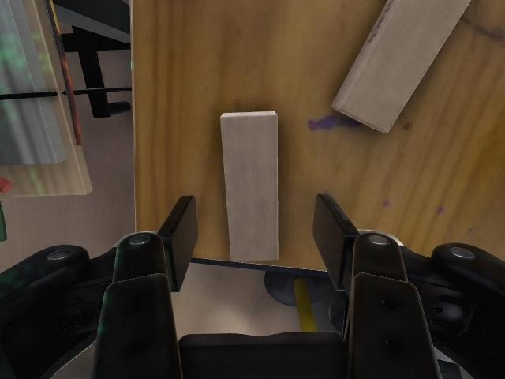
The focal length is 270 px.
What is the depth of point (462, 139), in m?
0.137
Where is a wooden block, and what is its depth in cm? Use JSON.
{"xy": [246, 129], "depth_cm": 12.0}
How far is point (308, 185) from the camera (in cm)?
14.6
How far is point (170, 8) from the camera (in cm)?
11.7
